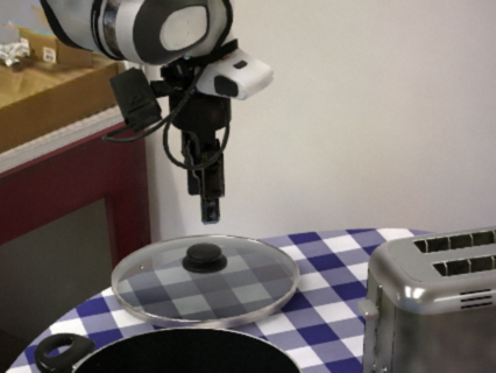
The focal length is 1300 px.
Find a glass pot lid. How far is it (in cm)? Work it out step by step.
Location: (174, 288)
Edges: (110, 281), (299, 281)
Apparent span = 299 - 110 = 189 px
Actual span ≈ 24.5 cm
Depth = focal length × actual span / apparent span = 1300 × 24.5 / 189 = 168.5 cm
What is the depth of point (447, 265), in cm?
133.2
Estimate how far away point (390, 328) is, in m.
1.318
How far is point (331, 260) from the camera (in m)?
1.757
